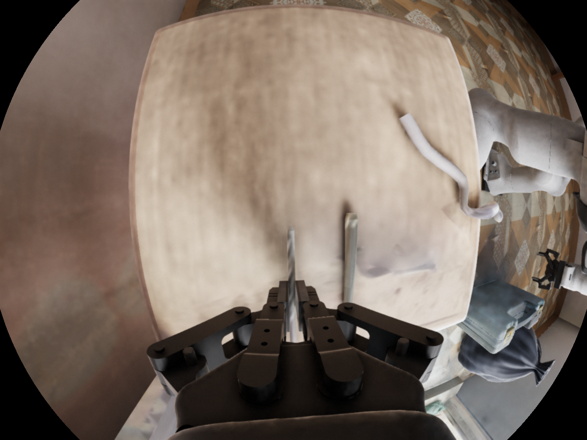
Question: What's the depth to the grey-blue toolbox at (499, 307) in millimeters?
Answer: The camera is 510mm from the grey-blue toolbox at (499, 307).

Question: The grey metal rod at (350, 249) is less than 400mm from camera, true?
Answer: yep

Question: What's the spatial distance between the grey metal rod at (350, 249) and the grey-blue toolbox at (499, 307) in millimeters?
Answer: Looks like 924mm.

Question: Straight-line distance, point (95, 101) to point (253, 349) in millimeters?
Answer: It's about 571mm.

Question: Depth estimate for point (283, 19), please. Use millimeters.
Answer: It's about 143mm away.

Question: Which is nearest the camera out of point (102, 338) and point (283, 112)?
Answer: That would be point (283, 112).

